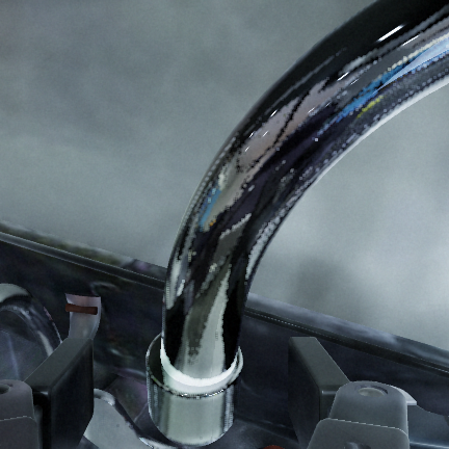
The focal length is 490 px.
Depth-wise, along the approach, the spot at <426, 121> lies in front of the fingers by 0.077 metres.
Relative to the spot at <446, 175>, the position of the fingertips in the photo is lower.
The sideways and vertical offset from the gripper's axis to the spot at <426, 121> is 0.098 metres to the right and 0.080 metres up.
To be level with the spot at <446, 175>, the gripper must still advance 0.084 metres.
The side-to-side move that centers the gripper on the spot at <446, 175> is 0.110 metres to the right.
